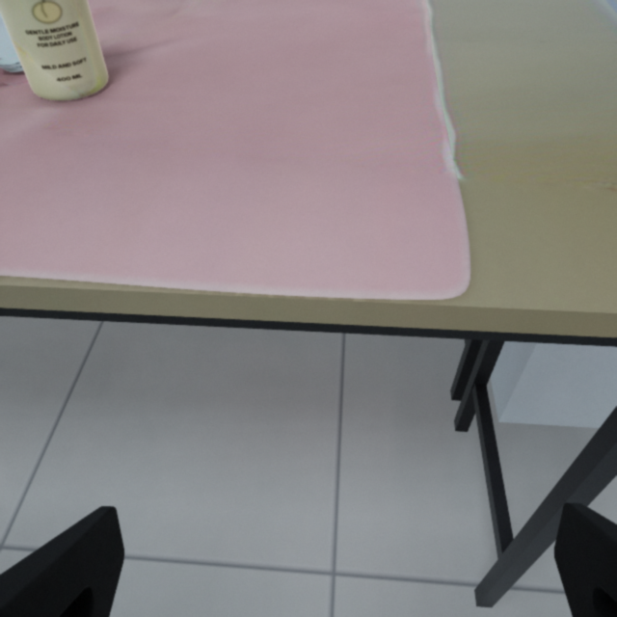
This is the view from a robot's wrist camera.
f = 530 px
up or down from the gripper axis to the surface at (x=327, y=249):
Down.
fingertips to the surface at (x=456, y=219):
297 mm.
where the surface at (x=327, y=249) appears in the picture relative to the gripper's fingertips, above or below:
Above.
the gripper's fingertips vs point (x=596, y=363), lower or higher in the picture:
Lower.
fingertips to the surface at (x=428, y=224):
287 mm.
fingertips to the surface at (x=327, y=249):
255 mm.
